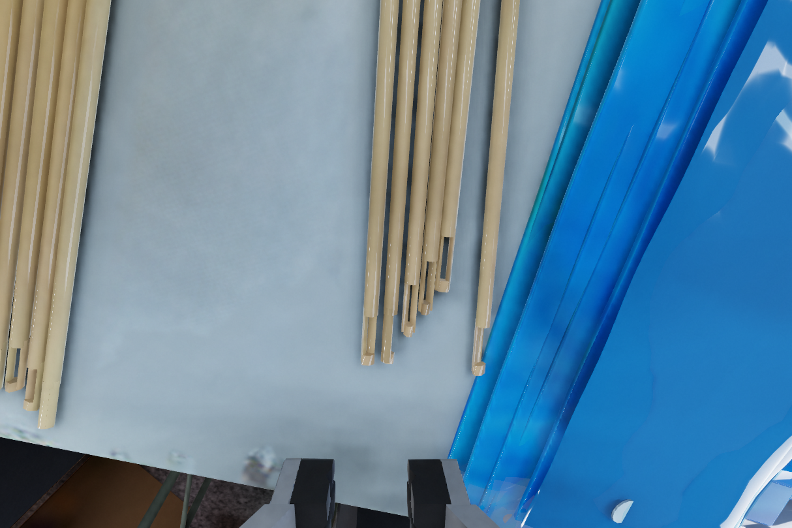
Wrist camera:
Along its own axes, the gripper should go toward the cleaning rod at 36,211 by 12.2 centimetres left and 7.8 centimetres up.
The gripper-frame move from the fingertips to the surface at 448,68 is 2.5 centimetres right, 12.5 centimetres up and 3.6 centimetres forward.
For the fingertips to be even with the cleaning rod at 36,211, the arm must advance 3.7 centimetres.
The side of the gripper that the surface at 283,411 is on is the left.
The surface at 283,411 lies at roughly 15.6 centimetres from the camera.
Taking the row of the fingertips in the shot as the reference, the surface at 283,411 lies above it.
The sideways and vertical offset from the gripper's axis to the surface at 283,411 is 4.0 centimetres left and 1.2 centimetres down.
